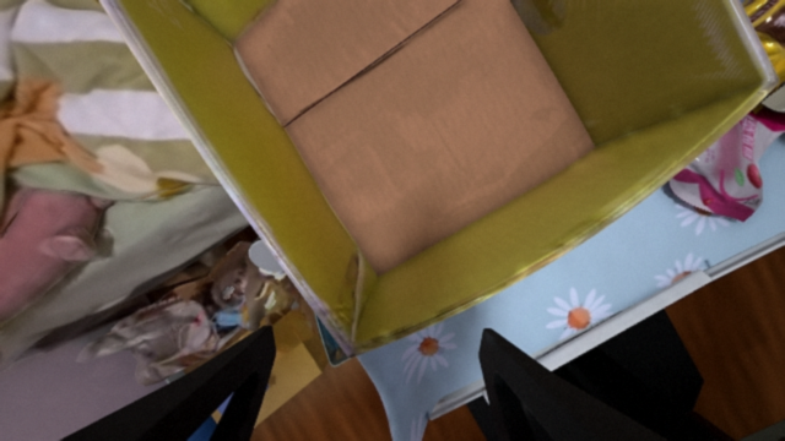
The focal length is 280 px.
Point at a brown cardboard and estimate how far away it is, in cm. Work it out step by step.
Position in the image: (416, 81)
Edges: (301, 156), (523, 23)
Size in pixels = √((523 - 301)² + (156 - 23)²) = 259 px
Real size ≈ 23.1 cm
Distance from the camera = focal length × real size / size in pixels = 280 × 23.1 / 259 = 25.0 cm
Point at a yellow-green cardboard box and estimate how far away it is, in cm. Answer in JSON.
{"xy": [650, 81], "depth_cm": 17.7}
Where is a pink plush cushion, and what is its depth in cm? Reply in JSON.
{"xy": [47, 214], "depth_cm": 44.1}
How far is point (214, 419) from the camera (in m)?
1.015
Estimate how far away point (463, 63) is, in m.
0.250
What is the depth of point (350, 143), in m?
0.261
